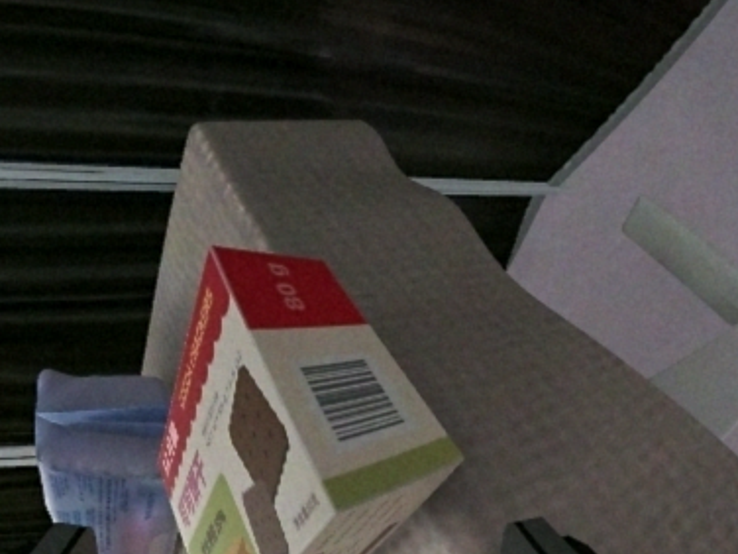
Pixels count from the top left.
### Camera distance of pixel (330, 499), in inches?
5.2

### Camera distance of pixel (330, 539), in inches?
5.8

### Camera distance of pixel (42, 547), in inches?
3.2

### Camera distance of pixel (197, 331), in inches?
7.8

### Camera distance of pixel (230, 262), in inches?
7.2

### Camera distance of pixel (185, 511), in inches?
9.1

